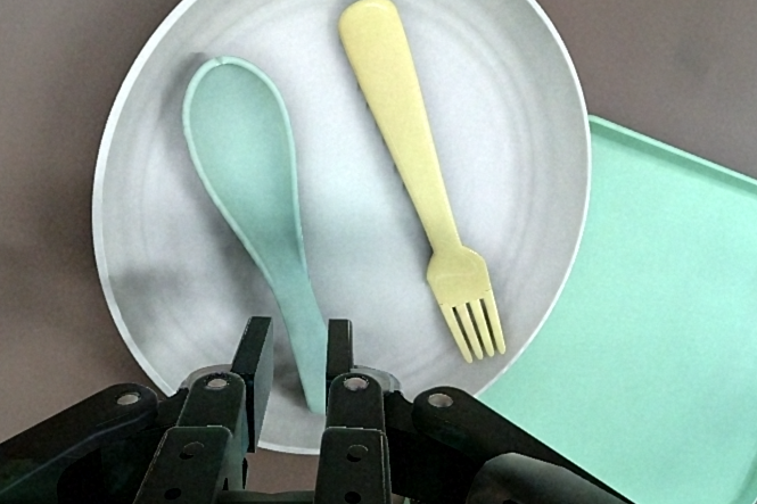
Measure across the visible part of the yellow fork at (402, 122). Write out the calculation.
Actual size ≈ 13.4 cm
Endpoints: (360, 0), (466, 302)
Apparent size = √((466 - 360)² + (302 - 0)²) = 320 px
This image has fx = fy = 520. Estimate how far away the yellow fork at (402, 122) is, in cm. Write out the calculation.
Depth = focal length × actual size / apparent size = 520 × 13.4 / 320 = 21.8 cm
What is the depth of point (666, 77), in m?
0.29
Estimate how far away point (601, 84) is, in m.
0.27
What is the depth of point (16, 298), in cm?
18.1
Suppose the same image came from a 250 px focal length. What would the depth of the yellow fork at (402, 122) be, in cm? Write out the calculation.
Depth = focal length × actual size / apparent size = 250 × 13.4 / 320 = 10.5 cm
